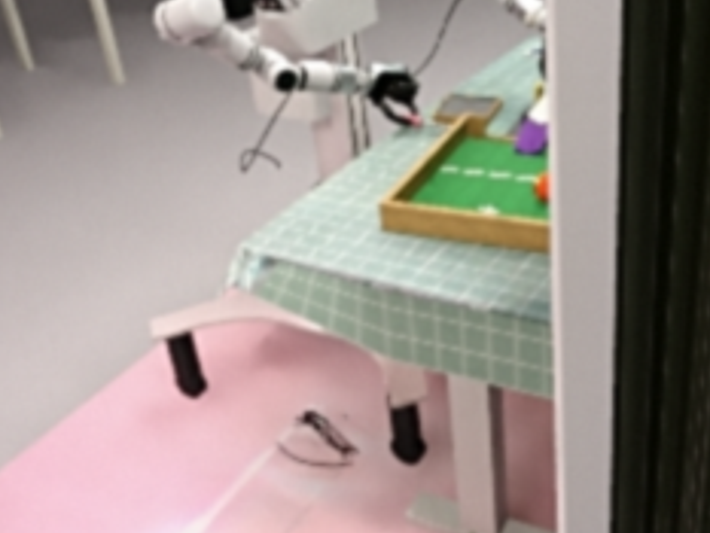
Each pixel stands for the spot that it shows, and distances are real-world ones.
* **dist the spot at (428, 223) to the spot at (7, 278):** 6.4 feet
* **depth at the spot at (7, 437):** 7.7 feet
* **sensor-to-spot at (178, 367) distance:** 7.6 feet
